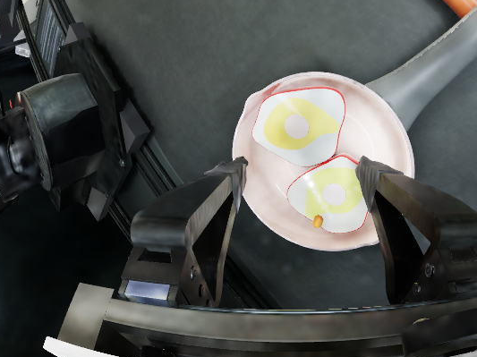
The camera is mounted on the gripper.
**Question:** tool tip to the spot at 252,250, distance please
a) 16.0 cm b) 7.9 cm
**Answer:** a) 16.0 cm

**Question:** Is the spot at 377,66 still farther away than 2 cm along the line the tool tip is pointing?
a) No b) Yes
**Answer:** b) Yes

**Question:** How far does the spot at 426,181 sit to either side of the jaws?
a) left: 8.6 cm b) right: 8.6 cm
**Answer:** b) right: 8.6 cm

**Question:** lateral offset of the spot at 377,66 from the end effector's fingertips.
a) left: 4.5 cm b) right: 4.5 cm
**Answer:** b) right: 4.5 cm

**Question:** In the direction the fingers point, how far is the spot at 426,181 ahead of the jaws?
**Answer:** 0.9 cm

